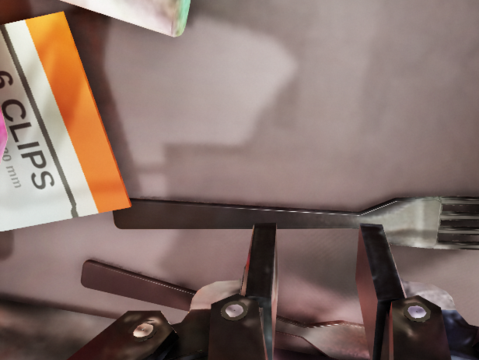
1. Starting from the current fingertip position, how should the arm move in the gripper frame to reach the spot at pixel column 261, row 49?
Shift 0.019m to the left, 0.051m up and 0.050m forward.
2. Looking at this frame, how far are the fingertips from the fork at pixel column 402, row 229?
That's about 0.056m.
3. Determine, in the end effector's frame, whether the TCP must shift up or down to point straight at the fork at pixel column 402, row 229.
For pointing at the fork at pixel column 402, row 229, the required vertical shift in the gripper frame is down.
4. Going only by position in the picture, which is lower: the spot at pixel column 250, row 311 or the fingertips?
In the picture, the spot at pixel column 250, row 311 appears lower than the fingertips.
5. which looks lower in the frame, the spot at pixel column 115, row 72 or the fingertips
The fingertips are lower in the frame.
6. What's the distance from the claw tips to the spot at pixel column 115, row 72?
Around 0.099m, I'd say.
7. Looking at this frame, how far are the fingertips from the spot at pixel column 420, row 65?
Estimated at 0.076m.
